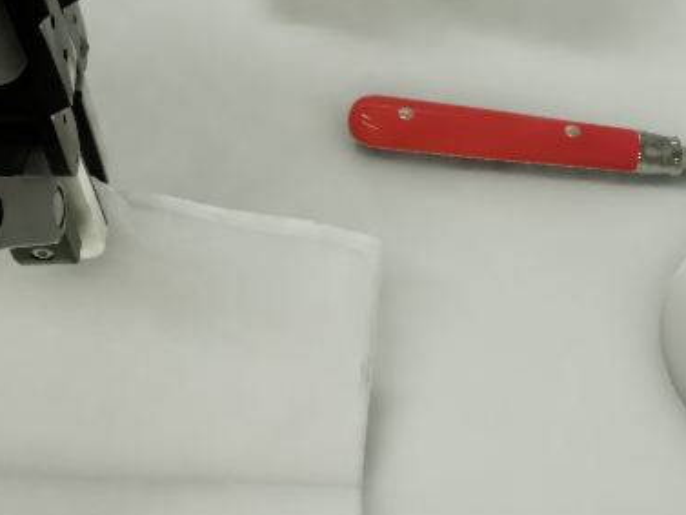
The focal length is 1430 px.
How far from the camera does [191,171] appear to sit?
41.5 centimetres

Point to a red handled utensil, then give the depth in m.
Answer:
(490,128), 0.426 m

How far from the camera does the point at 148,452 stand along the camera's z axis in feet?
1.17

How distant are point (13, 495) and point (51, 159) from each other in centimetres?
11.6

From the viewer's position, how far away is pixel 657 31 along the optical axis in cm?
47.3

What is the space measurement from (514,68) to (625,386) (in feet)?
0.36

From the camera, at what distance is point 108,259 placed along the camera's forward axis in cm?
32.7

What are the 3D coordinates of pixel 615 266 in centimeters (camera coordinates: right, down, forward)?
(7.9, 0.3, 42.4)

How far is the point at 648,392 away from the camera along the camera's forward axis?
404 mm

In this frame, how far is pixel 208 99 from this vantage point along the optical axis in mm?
429

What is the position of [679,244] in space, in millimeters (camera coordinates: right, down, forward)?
(99, -4, 432)

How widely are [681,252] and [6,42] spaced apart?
254mm

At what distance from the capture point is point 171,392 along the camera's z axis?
0.35m

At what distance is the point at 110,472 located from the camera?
0.36m

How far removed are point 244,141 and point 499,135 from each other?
0.247 feet
